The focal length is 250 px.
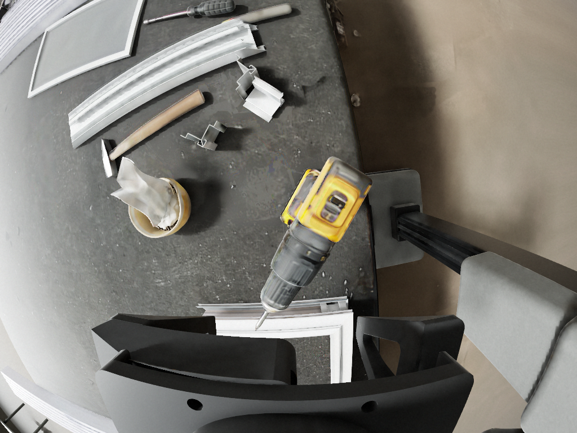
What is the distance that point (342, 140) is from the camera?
0.43 m

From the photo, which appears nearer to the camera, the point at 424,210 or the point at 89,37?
the point at 89,37

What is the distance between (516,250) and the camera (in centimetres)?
42.7

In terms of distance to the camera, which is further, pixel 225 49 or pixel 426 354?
pixel 225 49

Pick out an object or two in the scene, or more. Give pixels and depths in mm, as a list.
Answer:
- crumpled white sheet (151, 194): 356 mm
- white metal profile (261, 97): 410 mm
- yellow cordless drill (337, 186): 226 mm
- wooden handled hammer (155, 122): 411 mm
- long white profile (204, 52): 390 mm
- grey corner connector (208, 144): 395 mm

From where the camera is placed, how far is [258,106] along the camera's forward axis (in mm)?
412

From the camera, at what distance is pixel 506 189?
128.3cm

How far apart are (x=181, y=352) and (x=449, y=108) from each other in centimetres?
168.6

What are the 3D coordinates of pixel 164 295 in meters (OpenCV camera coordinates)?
(-0.270, 0.172, 0.489)

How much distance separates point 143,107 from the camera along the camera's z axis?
427mm

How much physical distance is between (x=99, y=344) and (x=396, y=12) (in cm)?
186.7

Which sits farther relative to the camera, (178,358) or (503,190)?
(503,190)

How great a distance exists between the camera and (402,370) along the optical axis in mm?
82

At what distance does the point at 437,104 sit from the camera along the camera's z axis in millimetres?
1227

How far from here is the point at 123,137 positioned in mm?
437

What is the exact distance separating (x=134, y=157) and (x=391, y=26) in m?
1.57

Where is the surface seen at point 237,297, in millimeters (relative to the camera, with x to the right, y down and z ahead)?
(-102, 162, 482)

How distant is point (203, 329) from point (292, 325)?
1.061ft
